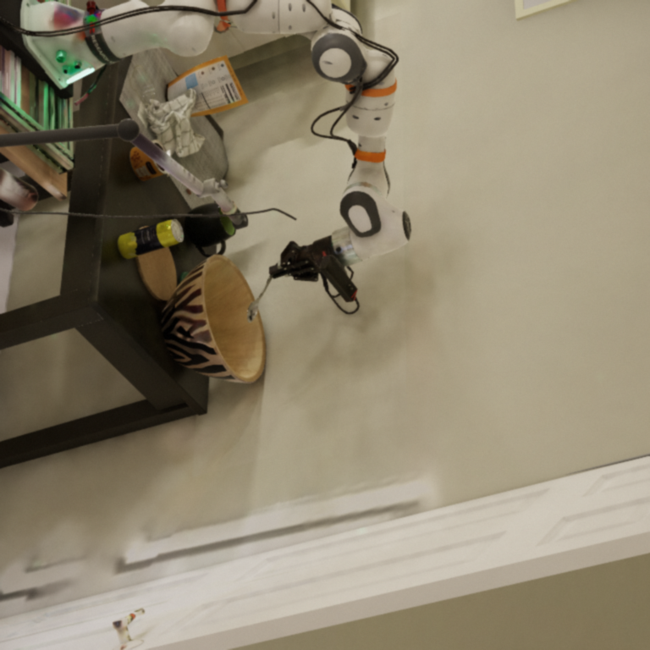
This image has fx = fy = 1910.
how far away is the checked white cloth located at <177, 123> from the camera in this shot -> Around 15.4 feet.
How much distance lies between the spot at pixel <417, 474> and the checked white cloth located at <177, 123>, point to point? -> Around 3.7 feet.
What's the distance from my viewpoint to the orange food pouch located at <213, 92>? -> Around 15.7 feet.
